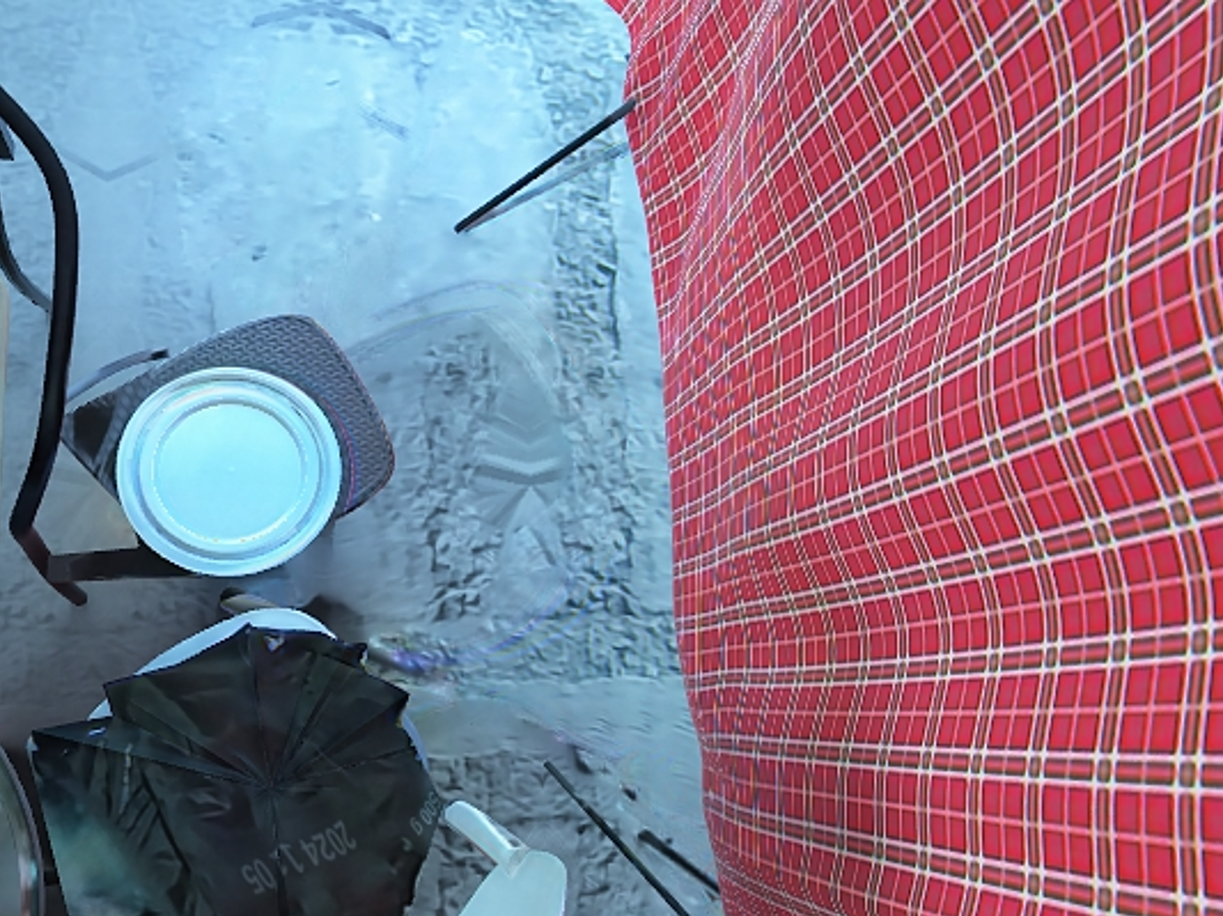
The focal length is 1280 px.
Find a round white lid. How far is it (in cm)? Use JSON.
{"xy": [182, 469], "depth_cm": 150.6}
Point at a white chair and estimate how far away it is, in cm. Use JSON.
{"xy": [540, 891], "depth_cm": 128.8}
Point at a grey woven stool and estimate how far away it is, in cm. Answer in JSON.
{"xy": [306, 354], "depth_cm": 158.8}
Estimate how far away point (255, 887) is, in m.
1.431
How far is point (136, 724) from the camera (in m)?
1.450
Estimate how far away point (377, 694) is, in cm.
147.9
